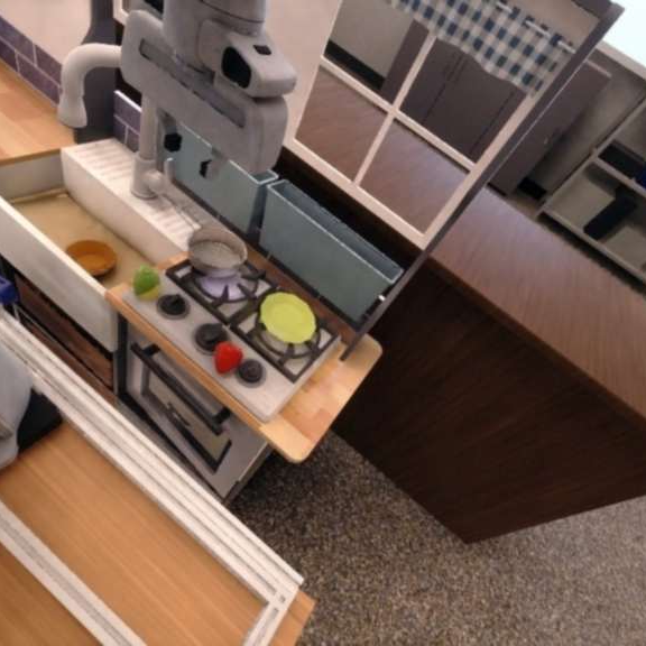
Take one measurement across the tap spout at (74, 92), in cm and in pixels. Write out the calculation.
True size ~ 12.2 cm
Edge pixels: (59, 119), (103, 43)
Apparent size = sqrt((103 - 59)**2 + (119 - 43)**2) = 88 px
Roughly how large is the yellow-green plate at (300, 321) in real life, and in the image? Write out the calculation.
True size ~ 9.5 cm
Edge pixels: (263, 302), (312, 333)
Apparent size = sqrt((312 - 263)**2 + (333 - 302)**2) = 58 px
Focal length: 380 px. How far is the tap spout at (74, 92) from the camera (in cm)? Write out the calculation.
Distance = focal length * true size / apparent size = 380 * 12.2 / 88 = 52.7 cm
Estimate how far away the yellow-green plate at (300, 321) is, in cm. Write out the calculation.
Distance = focal length * true size / apparent size = 380 * 9.5 / 58 = 62.2 cm
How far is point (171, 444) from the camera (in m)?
0.814
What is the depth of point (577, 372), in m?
0.674
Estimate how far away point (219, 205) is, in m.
0.699
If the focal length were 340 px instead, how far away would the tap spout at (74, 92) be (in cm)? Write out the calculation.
Distance = focal length * true size / apparent size = 340 * 12.2 / 88 = 47.1 cm
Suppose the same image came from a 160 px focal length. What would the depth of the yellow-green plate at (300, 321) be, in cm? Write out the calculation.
Distance = focal length * true size / apparent size = 160 * 9.5 / 58 = 26.2 cm
